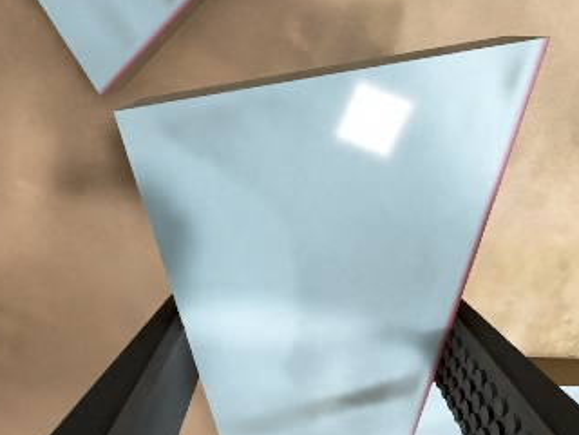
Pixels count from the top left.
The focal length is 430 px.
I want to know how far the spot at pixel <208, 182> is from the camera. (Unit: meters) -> 0.08 m
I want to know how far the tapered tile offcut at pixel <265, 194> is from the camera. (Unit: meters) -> 0.08 m
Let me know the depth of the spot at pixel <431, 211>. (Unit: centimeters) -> 8 cm
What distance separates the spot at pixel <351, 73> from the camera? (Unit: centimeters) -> 7 cm
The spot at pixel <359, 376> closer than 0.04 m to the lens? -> No
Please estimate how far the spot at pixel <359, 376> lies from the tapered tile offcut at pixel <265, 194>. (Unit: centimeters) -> 5 cm
